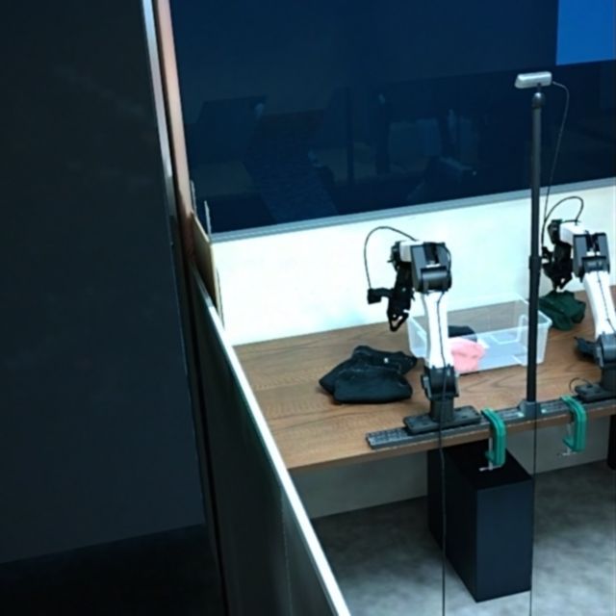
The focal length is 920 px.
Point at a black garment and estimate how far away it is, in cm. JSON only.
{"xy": [346, 385], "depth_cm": 263.8}
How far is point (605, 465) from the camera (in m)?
3.594
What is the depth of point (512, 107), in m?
3.049
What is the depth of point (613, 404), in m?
2.526
